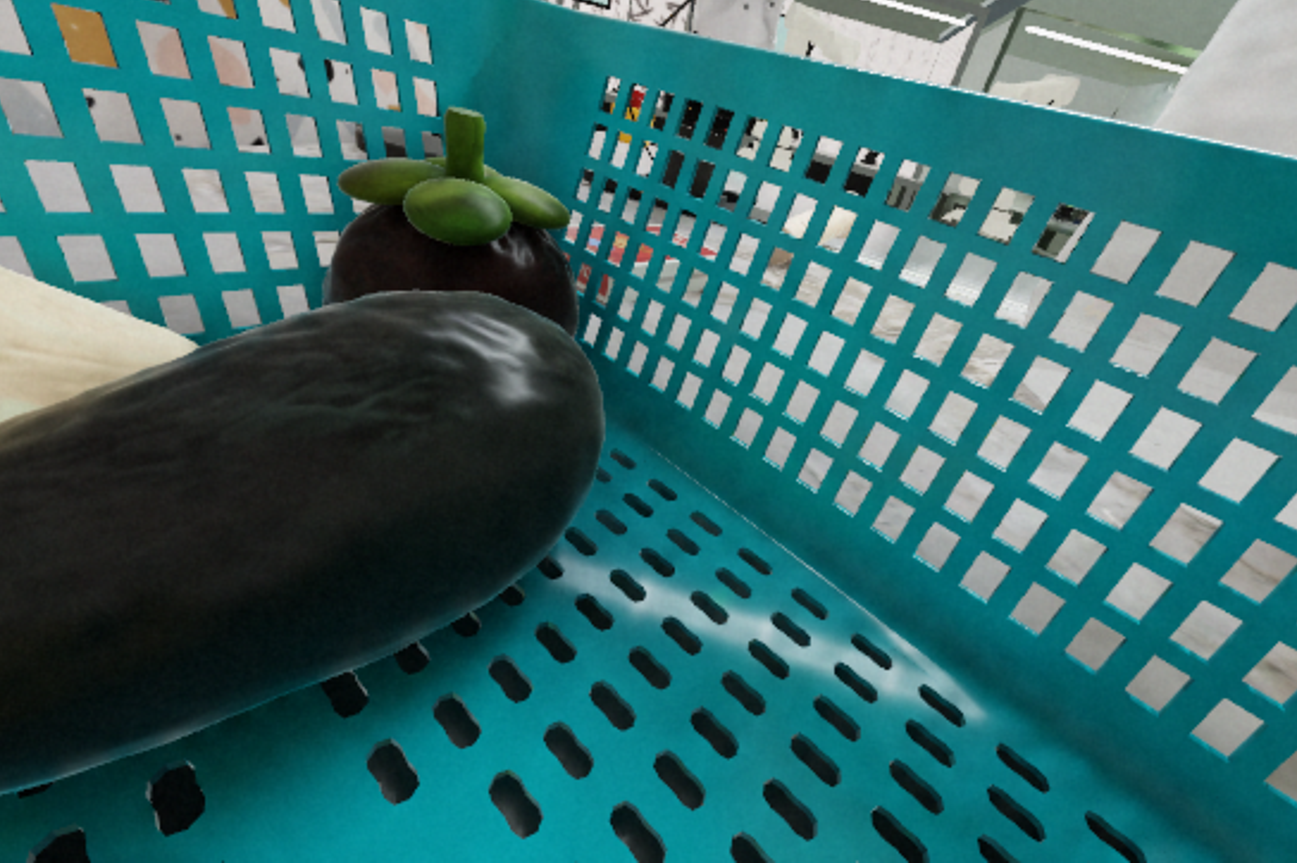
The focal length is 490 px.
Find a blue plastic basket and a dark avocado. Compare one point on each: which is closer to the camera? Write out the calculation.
Blue plastic basket: at (1174, 802), depth ≈ 9.0 cm
Dark avocado: at (447, 492), depth ≈ 6.3 cm
Comparison: 6.3 < 9.0
Closer to the camera: dark avocado
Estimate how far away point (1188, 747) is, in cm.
8.9
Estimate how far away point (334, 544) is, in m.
0.056
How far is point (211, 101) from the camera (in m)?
0.110
